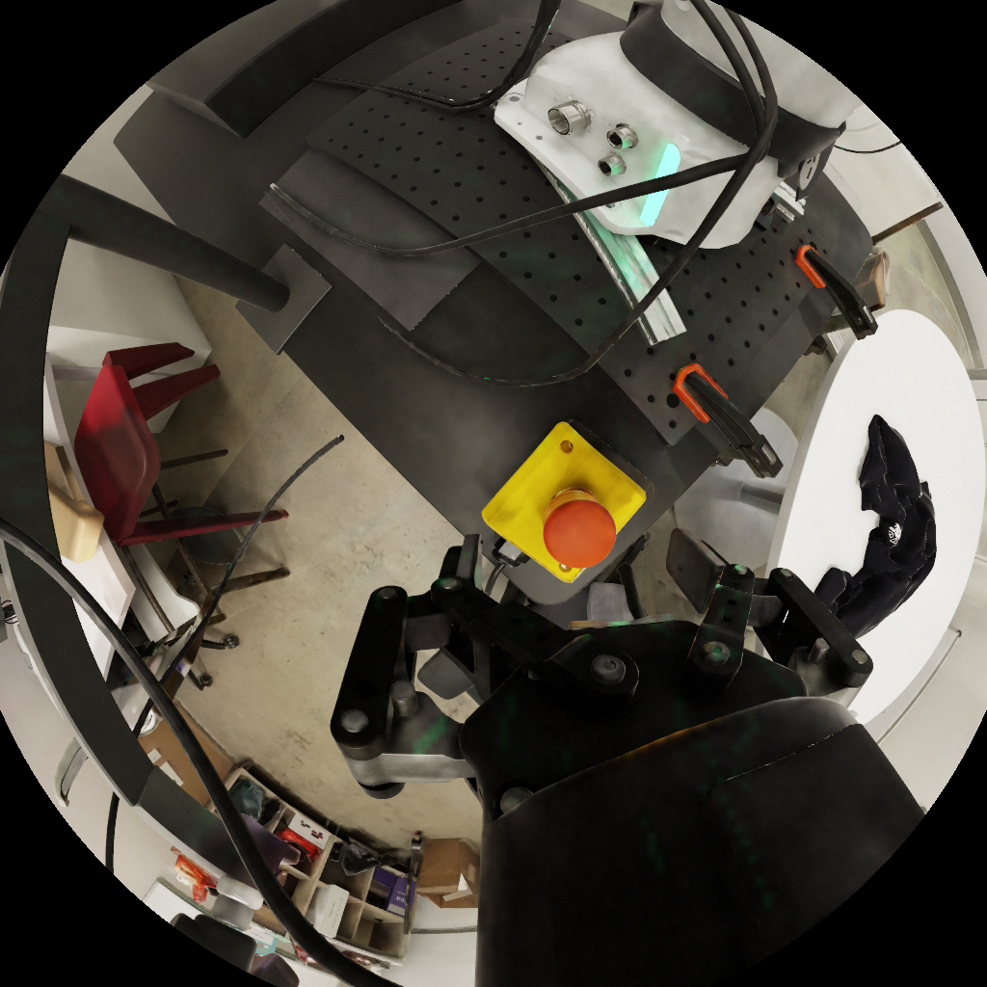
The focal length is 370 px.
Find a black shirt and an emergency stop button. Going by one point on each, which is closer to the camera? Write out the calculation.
Black shirt: at (855, 607), depth ≈ 35.9 cm
Emergency stop button: at (566, 538), depth ≈ 17.6 cm
Compare the depths: 17.6 < 35.9
Answer: emergency stop button
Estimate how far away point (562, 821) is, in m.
0.032
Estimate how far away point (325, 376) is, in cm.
26.7
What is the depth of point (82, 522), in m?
0.349
